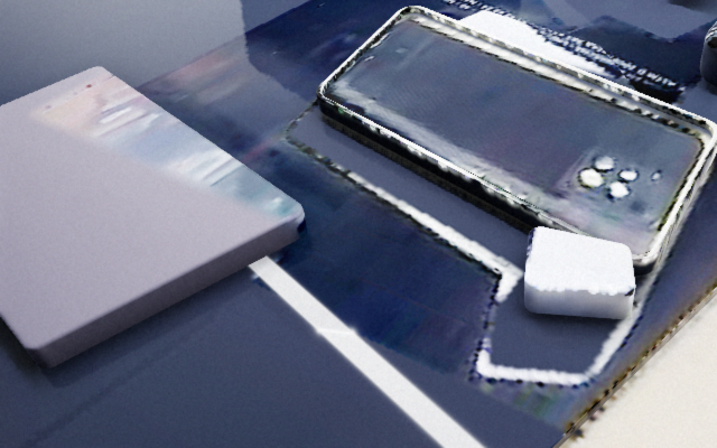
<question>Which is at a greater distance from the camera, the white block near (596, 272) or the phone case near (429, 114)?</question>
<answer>The phone case lies farther out.</answer>
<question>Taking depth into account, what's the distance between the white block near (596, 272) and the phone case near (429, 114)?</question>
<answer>Just about 11.3 centimeters.</answer>
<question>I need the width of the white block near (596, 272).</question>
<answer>Just about 3.4 centimeters.</answer>
